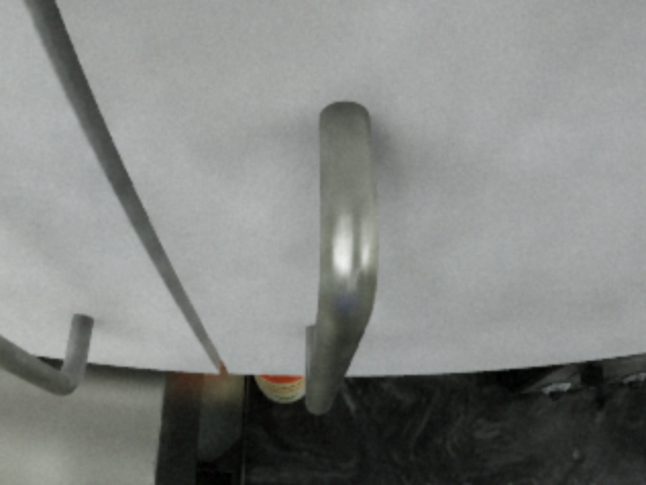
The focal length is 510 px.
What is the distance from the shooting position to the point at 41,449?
210mm

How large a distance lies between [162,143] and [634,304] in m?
0.168

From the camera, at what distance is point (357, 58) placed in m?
0.064

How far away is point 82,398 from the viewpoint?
224 mm

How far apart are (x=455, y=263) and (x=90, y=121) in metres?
0.088

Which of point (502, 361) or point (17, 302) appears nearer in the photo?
point (17, 302)

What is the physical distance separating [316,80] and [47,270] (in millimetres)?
99

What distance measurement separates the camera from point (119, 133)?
0.076 metres

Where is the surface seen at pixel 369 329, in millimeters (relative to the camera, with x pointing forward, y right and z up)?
(166, 16, -29)

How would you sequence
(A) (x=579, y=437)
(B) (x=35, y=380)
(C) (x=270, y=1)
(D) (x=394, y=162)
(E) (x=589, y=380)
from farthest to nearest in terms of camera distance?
(A) (x=579, y=437) → (E) (x=589, y=380) → (B) (x=35, y=380) → (D) (x=394, y=162) → (C) (x=270, y=1)

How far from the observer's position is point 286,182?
3.52 inches

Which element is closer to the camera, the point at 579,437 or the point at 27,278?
the point at 27,278

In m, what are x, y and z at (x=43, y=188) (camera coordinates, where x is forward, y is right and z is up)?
(0.089, -0.055, 0.010)

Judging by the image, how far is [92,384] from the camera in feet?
0.748

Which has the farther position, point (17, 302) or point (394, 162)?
point (17, 302)

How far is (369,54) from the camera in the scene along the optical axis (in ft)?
0.206

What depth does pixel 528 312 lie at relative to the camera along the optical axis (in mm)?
159

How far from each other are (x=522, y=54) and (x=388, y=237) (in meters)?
0.054

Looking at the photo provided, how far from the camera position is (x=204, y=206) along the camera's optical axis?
0.097 meters

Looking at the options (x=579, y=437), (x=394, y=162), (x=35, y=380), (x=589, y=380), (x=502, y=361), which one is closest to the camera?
(x=394, y=162)

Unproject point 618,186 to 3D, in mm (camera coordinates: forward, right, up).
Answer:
(92, 61, 10)

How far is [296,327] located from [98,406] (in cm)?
12.9

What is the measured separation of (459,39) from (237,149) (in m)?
0.039
